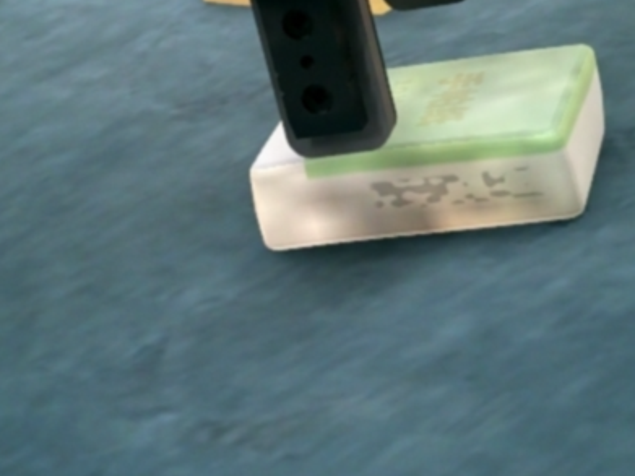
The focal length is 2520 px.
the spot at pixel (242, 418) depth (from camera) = 0.488 meters
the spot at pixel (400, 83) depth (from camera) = 0.573 meters
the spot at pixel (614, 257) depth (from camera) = 0.513 meters
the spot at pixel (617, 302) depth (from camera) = 0.494 meters
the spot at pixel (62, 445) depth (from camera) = 0.496 meters
